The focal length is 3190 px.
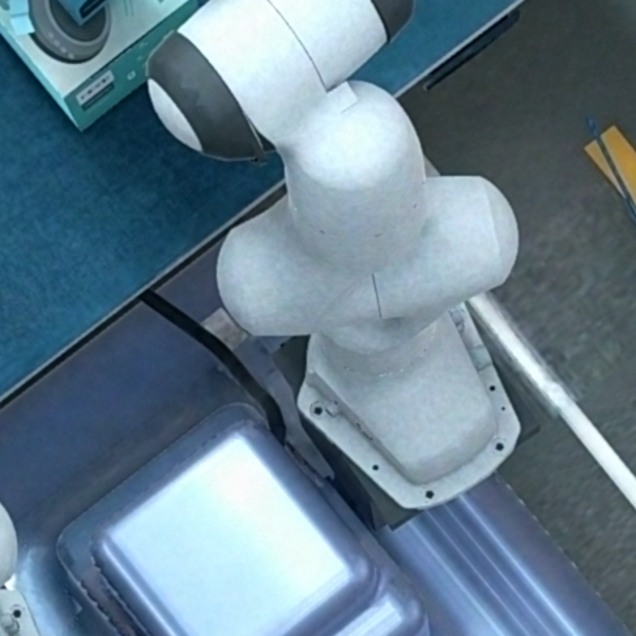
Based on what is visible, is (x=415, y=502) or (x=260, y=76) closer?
(x=260, y=76)

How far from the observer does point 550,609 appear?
3314mm

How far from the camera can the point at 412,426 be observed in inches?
115.08

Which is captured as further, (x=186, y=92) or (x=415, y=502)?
(x=415, y=502)

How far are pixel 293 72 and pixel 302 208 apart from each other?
0.146 m

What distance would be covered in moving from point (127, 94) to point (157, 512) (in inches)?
16.82

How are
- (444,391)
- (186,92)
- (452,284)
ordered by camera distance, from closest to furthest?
(186,92)
(452,284)
(444,391)

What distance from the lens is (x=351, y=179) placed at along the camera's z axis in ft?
7.957

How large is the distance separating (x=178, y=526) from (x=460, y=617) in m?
0.464

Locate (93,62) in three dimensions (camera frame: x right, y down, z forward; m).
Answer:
(-0.214, -0.244, 3.045)

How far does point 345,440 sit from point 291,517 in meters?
0.089

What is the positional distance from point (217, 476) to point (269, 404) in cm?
11.1

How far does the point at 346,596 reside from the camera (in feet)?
9.752

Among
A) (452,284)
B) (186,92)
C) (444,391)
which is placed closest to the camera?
(186,92)

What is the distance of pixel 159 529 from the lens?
298.7 centimetres

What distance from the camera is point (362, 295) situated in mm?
2663

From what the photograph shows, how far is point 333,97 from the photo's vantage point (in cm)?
242.3

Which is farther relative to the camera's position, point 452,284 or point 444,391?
point 444,391

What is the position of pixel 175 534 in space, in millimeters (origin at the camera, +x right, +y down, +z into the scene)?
(-133, 203, 2985)

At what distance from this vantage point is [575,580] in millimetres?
3345

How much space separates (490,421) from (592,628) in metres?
0.436

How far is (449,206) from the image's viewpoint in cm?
266.3

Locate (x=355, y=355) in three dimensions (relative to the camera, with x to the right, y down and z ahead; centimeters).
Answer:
(3.4, 3.4, 282.2)
